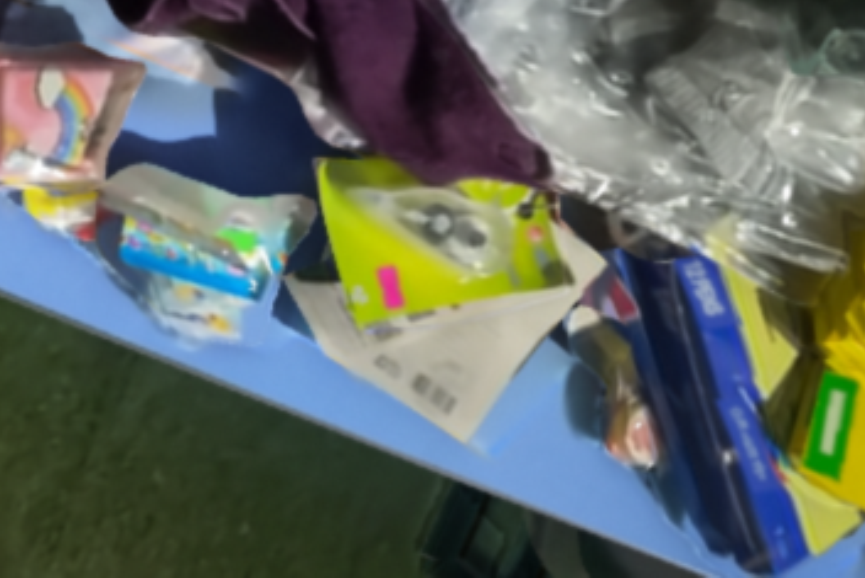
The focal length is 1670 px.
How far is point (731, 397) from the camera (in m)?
0.98
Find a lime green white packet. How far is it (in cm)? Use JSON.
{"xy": [463, 264], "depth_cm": 91.3}
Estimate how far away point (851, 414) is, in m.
0.98
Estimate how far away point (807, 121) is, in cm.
92.3
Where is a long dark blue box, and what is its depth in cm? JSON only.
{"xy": [689, 446], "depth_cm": 97.1}
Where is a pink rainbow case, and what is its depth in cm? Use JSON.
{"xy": [77, 92], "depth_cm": 88.6}
